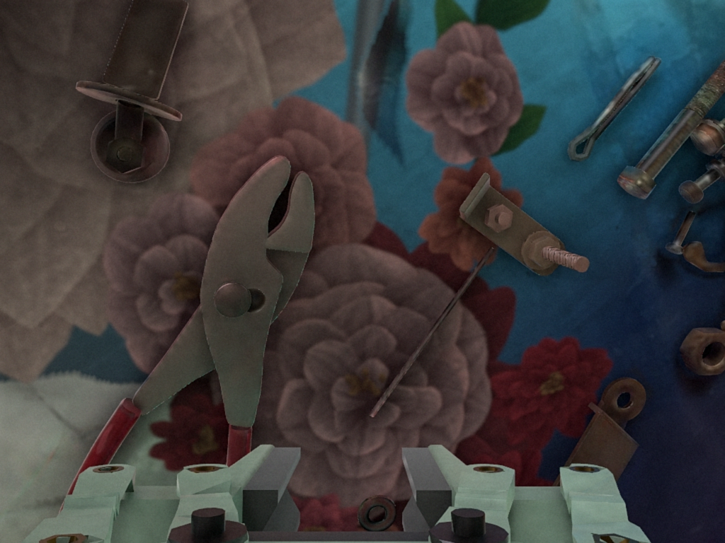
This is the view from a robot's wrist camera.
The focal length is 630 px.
The range from the camera to the flat rusty strap near (x=617, y=448) is ten inches.
Along the camera's viewing axis, the red handled pliers near (x=262, y=276) are eight inches out.
The z-distance from the camera to the thin metal rod near (x=393, y=384) is nine inches.
The camera depth at point (x=548, y=433) is ten inches.
The split pin near (x=609, y=117) and the flat rusty strap near (x=617, y=448) are five inches apart.
Relative to the camera, the large metal bolt near (x=638, y=182) sits at a depth of nine inches.
